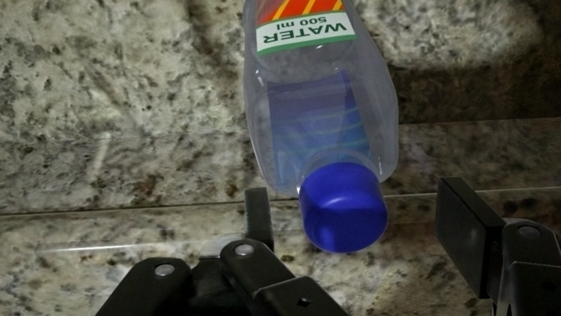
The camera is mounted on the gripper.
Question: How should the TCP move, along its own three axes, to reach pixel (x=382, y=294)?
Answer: 4.5 centimetres to the right / 11.0 centimetres down / 10.6 centimetres forward

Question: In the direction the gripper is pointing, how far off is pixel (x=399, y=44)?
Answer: about 18.3 centimetres

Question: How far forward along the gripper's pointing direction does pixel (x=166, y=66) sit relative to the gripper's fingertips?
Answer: about 18.6 centimetres

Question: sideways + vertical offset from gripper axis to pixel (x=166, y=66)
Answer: 8.6 centimetres to the left / 1.5 centimetres up

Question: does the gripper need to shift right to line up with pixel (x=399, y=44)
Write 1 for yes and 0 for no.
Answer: 1

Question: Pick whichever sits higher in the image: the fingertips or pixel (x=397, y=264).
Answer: the fingertips

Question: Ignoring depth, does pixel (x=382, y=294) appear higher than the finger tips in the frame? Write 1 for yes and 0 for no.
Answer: 0

